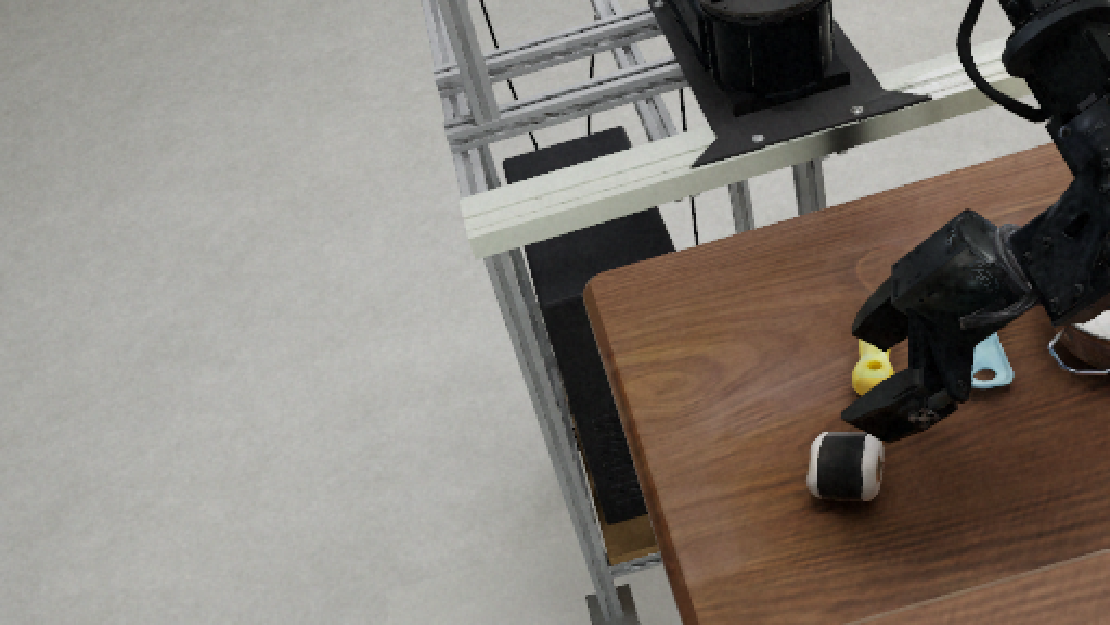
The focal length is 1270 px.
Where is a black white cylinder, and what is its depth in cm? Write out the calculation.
Location: (855, 465)
Edge pixels: (809, 466), (882, 466)
Size in pixels = 882 - 809 = 73 px
Physical size ≈ 3.7 cm
Distance = focal length * physical size / size in pixels = 1270 * 3.7 / 73 = 64.4 cm
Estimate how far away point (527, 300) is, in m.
1.449
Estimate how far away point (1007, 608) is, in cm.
45.6
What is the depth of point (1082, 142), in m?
0.526
